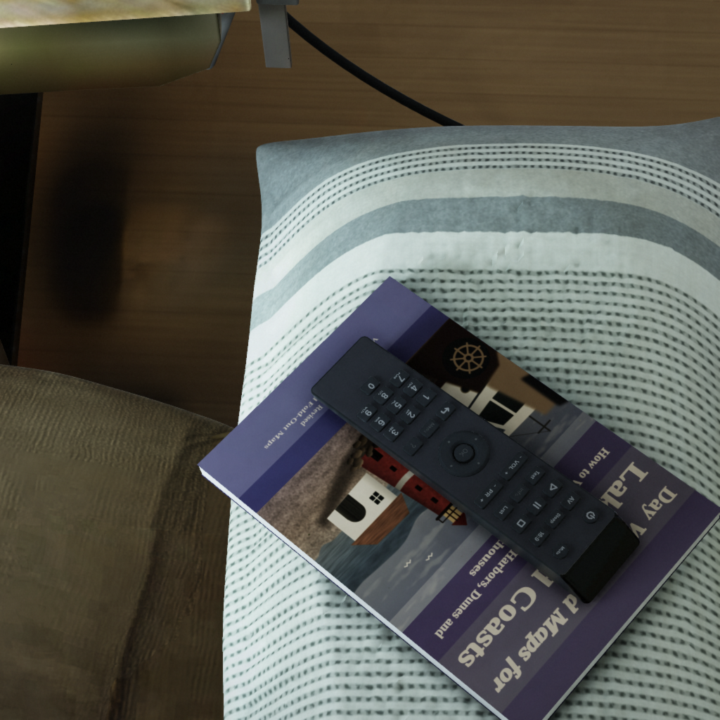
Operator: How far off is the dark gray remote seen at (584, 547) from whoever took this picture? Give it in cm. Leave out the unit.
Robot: 81.1
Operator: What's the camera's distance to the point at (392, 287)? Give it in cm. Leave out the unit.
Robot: 91.9
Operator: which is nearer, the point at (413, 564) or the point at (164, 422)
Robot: point at (413, 564)
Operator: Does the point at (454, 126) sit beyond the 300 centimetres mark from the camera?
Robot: nope
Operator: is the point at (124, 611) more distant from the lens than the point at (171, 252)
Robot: nope
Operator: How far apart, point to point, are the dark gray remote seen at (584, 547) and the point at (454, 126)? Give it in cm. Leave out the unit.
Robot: 33.3
